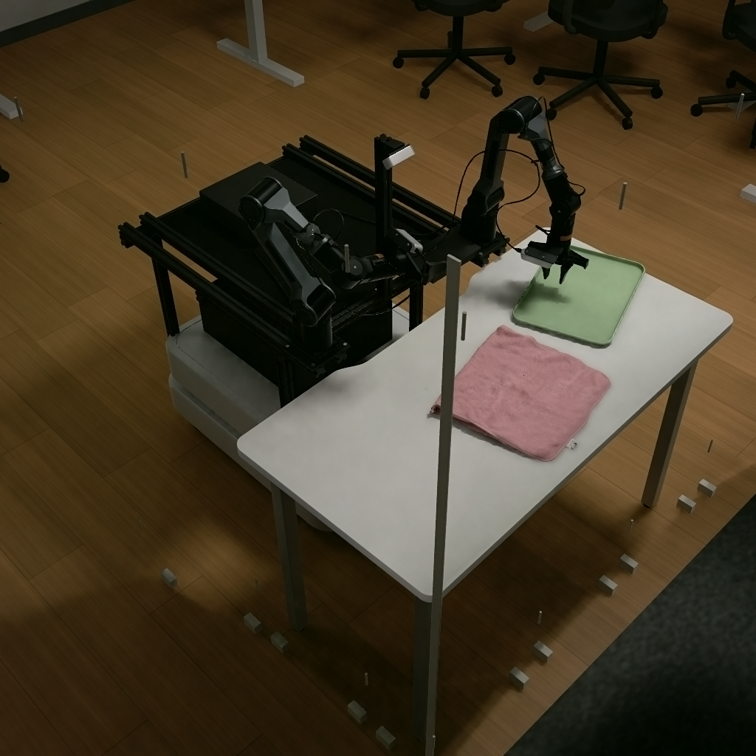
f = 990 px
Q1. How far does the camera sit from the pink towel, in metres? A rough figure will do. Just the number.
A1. 2.3

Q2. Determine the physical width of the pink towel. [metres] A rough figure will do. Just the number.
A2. 0.3

